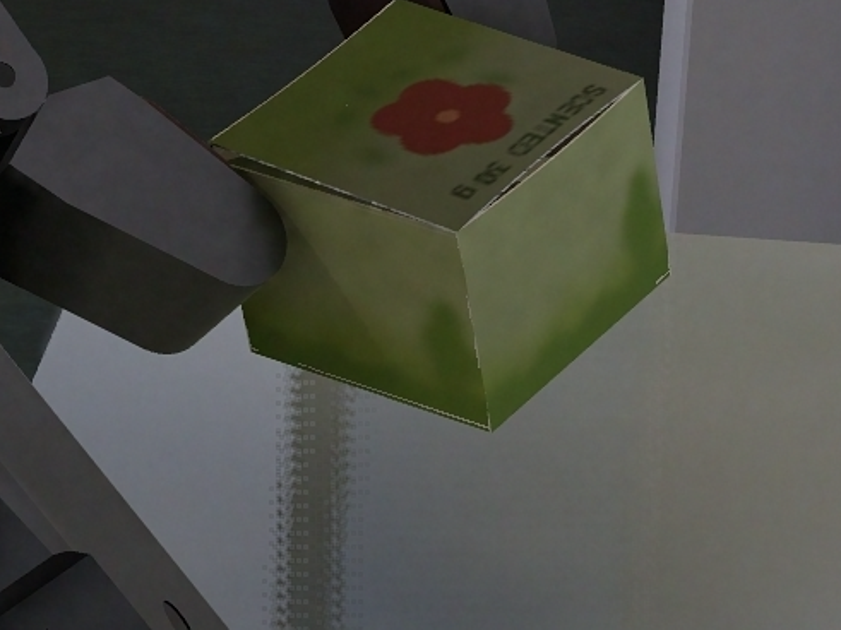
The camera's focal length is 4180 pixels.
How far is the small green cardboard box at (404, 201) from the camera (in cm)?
79.0
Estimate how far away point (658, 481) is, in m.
0.891
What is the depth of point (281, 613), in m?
0.803
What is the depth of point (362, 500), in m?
0.869
